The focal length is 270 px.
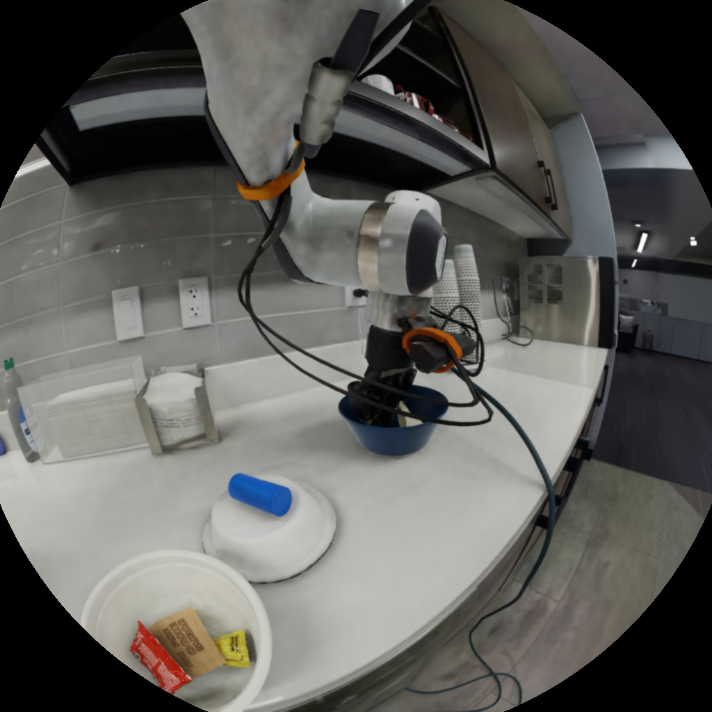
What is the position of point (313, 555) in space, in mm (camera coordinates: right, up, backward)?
(-40, -187, -199)

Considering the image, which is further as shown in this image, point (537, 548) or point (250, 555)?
point (537, 548)

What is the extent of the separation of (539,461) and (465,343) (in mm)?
187

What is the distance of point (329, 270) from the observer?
25.1cm

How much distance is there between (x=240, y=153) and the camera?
0.132m

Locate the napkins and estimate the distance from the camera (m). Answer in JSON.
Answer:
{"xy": [172, 407], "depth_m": 0.386}

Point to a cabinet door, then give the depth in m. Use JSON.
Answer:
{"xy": [506, 137], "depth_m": 0.581}

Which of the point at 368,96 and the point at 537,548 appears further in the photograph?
the point at 537,548

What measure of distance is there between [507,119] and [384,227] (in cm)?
101.2

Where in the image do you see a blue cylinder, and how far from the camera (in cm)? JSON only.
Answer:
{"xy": [274, 494], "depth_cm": 20.3}

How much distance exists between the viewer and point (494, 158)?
0.533 metres

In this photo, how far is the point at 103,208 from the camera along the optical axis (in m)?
0.340

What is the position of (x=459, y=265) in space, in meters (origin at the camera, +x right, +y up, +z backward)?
(0.323, 0.279, -0.750)

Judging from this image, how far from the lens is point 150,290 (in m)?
0.455

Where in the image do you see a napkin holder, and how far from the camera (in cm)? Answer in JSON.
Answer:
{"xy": [108, 389], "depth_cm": 33.3}

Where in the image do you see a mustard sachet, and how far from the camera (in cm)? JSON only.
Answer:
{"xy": [242, 635], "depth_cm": 10.2}

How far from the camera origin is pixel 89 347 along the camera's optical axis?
0.380 m

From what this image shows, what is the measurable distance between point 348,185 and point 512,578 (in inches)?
62.63

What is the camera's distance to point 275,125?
0.111 m

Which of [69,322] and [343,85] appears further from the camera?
[69,322]

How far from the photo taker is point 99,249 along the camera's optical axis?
14.15 inches

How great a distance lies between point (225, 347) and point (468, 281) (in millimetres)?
704
